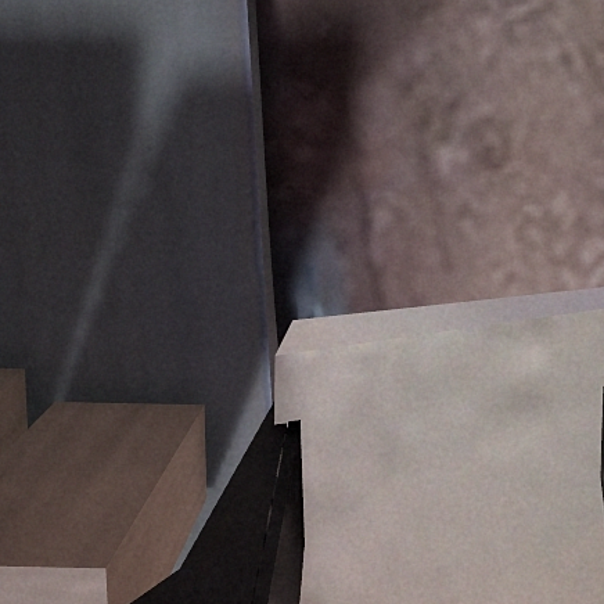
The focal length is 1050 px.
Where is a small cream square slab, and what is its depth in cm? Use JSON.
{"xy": [407, 492], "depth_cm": 10.6}
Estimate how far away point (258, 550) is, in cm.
8.6
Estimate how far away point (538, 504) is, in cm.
10.9
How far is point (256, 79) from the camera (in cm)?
24.4
